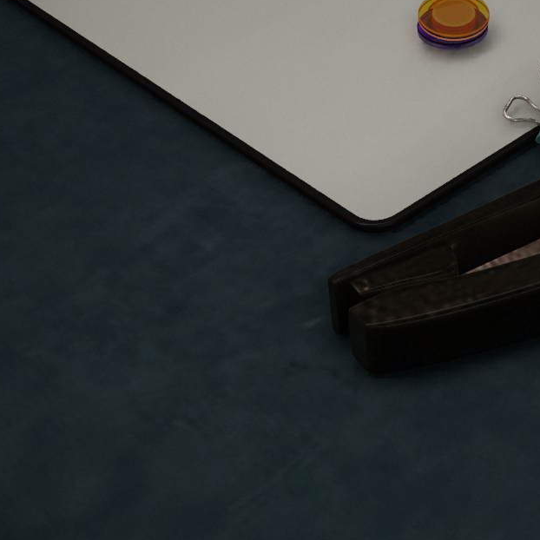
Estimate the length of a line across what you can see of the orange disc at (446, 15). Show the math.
Physical span ≈ 3.0 cm
Opposite edges: (417, 15), (489, 15)
Span in the image = 489 - 417 = 72 px
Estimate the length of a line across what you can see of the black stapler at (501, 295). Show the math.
Physical span ≈ 5.4 cm
Opposite edges: (465, 212), (522, 342)
Span in the image = sqrt((522 - 465)^2 + (342 - 212)^2) = 142 px
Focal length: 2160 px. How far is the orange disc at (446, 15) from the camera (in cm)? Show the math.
Distance from the camera = focal length * physical span / span in the image = 2160 * 3.0 / 72 = 90.0 cm
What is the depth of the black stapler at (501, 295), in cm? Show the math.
Distance from the camera = focal length * physical span / span in the image = 2160 * 5.4 / 142 = 82.1 cm
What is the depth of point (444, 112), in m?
0.880
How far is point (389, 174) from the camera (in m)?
0.851
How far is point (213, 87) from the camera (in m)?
0.899
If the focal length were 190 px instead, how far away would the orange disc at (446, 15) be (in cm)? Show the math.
Distance from the camera = focal length * physical span / span in the image = 190 * 3.0 / 72 = 7.9 cm
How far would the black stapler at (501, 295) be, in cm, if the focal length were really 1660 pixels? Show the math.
Distance from the camera = focal length * physical span / span in the image = 1660 * 5.4 / 142 = 63.1 cm
